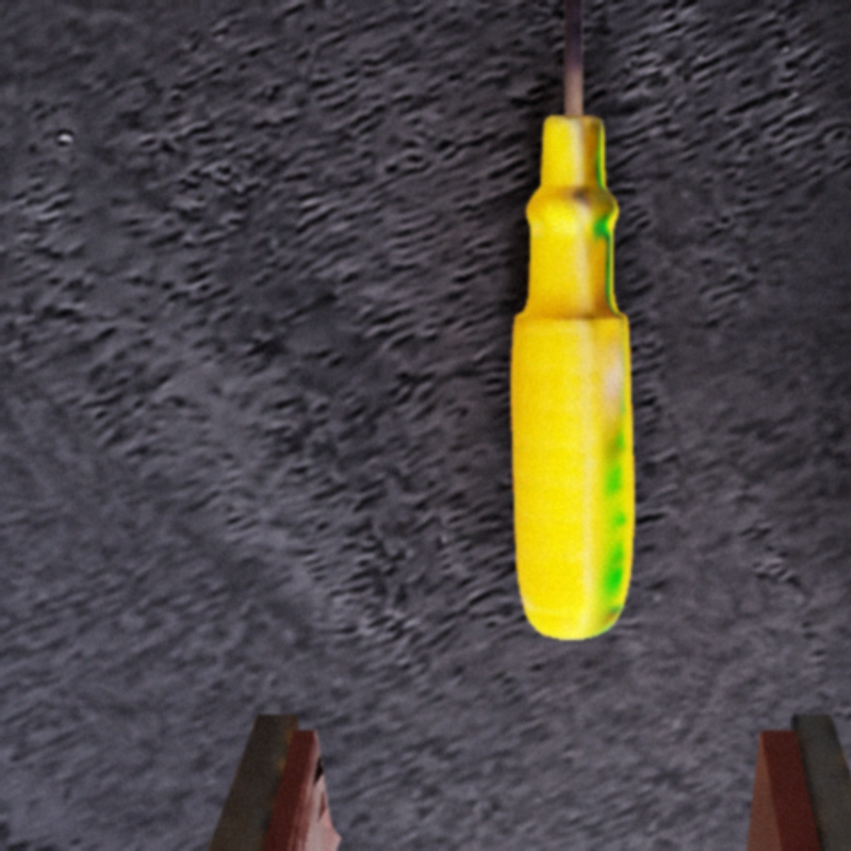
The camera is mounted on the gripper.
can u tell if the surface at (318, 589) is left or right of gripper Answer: left
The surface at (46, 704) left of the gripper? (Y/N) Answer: Y
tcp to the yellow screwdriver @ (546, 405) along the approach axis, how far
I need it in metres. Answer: 0.060 metres
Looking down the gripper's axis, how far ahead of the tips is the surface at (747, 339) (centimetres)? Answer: 7.7 centimetres
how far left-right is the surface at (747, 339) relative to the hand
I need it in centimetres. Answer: 2.8 centimetres to the right
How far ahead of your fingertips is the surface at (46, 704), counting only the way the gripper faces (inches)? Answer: 2.2 inches
